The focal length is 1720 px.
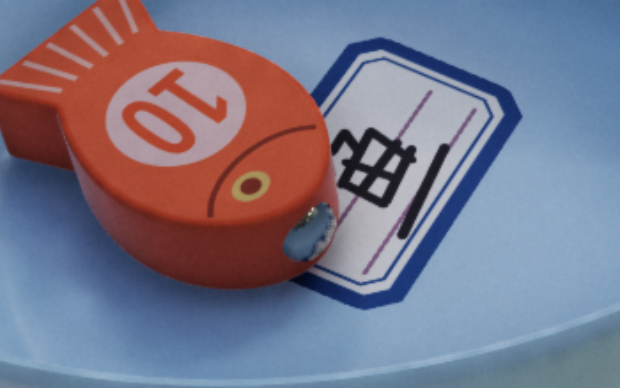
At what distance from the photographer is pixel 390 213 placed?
0.182 meters

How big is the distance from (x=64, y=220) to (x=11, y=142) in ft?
0.036

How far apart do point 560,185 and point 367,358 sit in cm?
2.9

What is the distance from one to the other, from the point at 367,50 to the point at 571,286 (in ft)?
0.136

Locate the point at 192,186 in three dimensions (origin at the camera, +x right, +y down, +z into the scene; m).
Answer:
(-0.012, -0.001, 0.172)

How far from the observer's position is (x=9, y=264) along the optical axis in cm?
18.4

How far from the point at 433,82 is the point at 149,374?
0.159ft

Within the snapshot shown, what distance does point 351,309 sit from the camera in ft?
0.572

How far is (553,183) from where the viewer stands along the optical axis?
0.598 ft

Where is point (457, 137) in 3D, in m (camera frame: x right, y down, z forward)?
(0.016, -0.006, 0.188)

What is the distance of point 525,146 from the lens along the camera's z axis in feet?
0.611

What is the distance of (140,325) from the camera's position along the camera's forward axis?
176 millimetres

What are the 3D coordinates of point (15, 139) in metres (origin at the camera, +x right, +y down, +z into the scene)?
(-0.033, -0.006, 0.189)

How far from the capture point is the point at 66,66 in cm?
18.5

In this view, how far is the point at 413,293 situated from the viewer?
17.5 centimetres

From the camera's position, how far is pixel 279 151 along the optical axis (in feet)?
0.571
